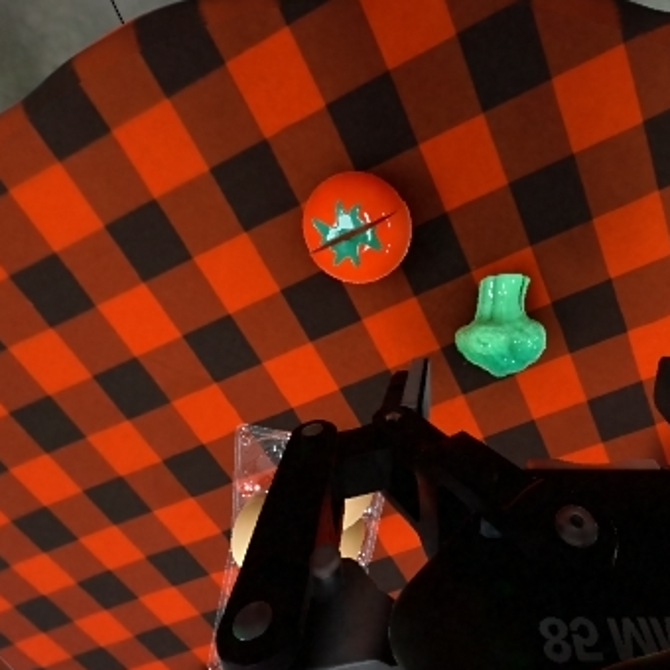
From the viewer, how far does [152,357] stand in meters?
0.339

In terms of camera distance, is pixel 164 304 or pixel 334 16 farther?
pixel 164 304

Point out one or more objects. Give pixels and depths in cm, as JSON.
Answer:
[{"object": "red tomato", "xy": [347, 205], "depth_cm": 20.9}]

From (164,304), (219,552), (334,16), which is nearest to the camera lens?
(334,16)

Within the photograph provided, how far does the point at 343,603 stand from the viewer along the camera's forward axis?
0.237 ft

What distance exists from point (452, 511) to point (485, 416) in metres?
0.207

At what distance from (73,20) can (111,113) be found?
39.33 inches

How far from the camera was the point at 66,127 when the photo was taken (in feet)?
0.954

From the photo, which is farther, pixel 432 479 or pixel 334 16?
pixel 334 16

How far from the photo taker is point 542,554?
0.194 ft

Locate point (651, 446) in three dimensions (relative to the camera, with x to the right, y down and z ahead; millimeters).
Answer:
(238, 83, 244)

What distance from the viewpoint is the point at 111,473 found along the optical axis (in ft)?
1.299

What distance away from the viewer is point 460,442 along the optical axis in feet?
0.288

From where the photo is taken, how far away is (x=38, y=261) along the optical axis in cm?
33.3

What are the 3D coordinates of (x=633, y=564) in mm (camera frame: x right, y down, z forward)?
(51, 39, 57)

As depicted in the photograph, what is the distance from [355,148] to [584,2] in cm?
14.1

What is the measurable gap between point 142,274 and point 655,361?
1.134 feet

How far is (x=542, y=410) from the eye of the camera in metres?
0.261
